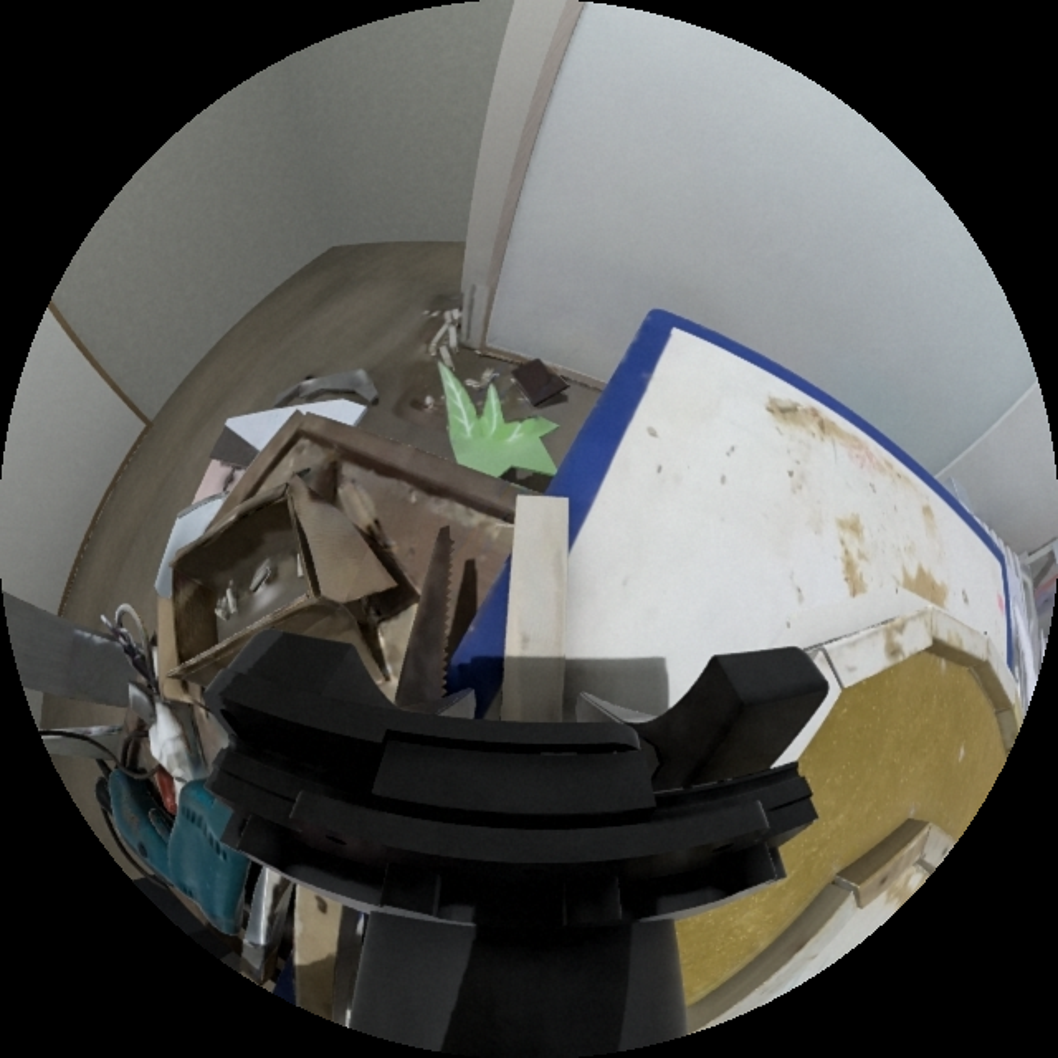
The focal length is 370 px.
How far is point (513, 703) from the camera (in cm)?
14.3
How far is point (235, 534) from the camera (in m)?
0.203
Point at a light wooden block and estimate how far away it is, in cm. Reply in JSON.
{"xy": [544, 587], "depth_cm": 16.5}
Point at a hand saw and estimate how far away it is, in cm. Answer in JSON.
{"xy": [415, 683], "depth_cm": 16.1}
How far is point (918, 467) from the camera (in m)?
0.238
